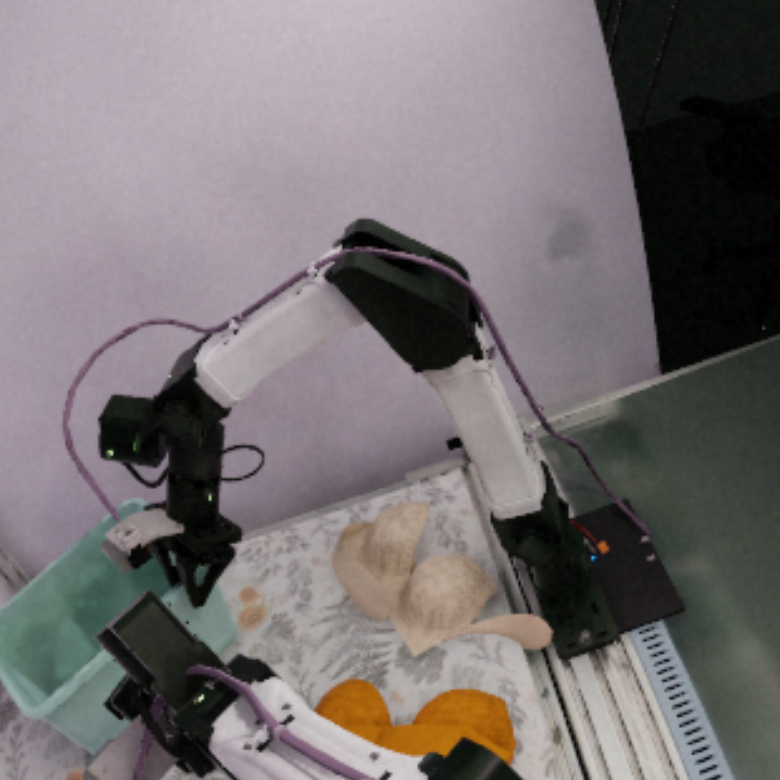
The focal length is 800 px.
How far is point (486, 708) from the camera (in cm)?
75.8
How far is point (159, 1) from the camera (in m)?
0.75
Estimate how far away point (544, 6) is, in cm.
76.5
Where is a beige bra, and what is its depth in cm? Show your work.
Location: (431, 612)
Endpoints: (397, 633), (472, 558)
Size in the image = √((472 - 397)² + (633 - 558)²) = 106 px
Actual size ≈ 12.1 cm
Depth = focal length × actual size / size in the image = 800 × 12.1 / 106 = 91.3 cm
